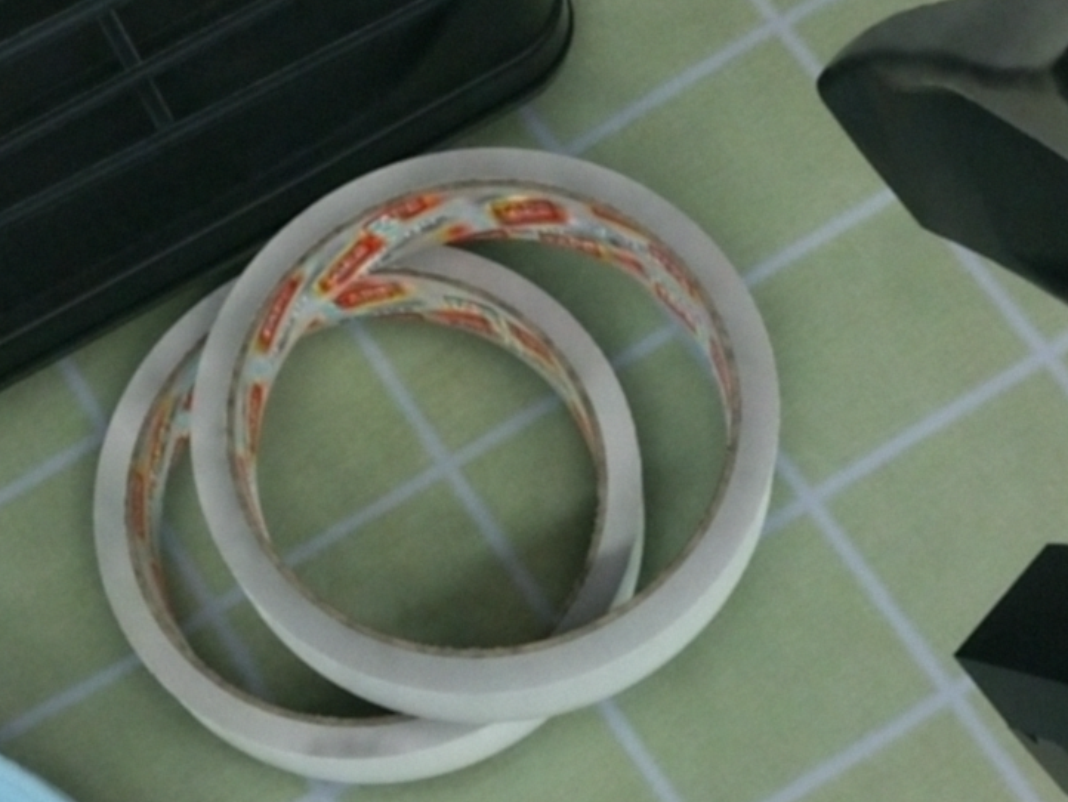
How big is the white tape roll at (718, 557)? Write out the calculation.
True span ≈ 9.1 cm
Opposite edges: (190, 435), (778, 435)
Apparent span = 778 − 190 = 588 px
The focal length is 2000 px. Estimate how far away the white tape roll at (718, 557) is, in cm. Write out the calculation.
Distance from the camera = focal length × true span / apparent span = 2000 × 9.1 / 588 = 31.0 cm
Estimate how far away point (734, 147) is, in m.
0.359
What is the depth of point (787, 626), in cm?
33.0
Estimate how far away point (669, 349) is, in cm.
34.8
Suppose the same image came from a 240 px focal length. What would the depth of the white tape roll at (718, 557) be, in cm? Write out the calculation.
Distance from the camera = focal length × true span / apparent span = 240 × 9.1 / 588 = 3.7 cm
